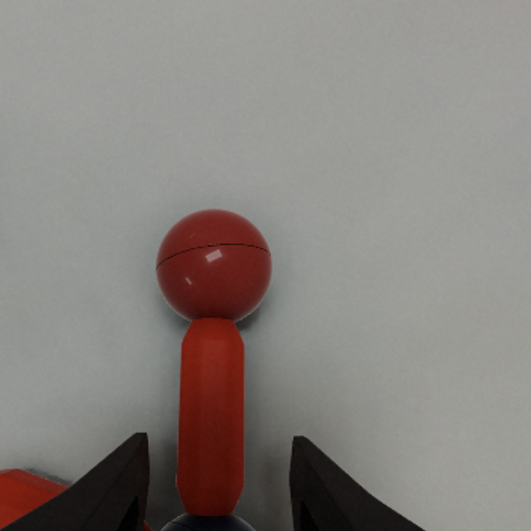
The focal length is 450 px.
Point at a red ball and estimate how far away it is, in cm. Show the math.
Position in the image: (191, 262)
Endpoints: (155, 265), (272, 265)
Apparent size = 272 - 155 = 117 px
True size ~ 3.3 cm
Depth = focal length * true size / apparent size = 450 * 3.3 / 117 = 12.7 cm
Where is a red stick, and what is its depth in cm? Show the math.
Position in the image: (212, 369)
Endpoints: (210, 318), (210, 515)
Apparent size = 515 - 318 = 197 px
True size ~ 5.0 cm
Depth = focal length * true size / apparent size = 450 * 5.0 / 197 = 11.4 cm
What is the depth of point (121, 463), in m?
0.09
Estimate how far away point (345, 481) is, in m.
0.08
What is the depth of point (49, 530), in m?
0.06
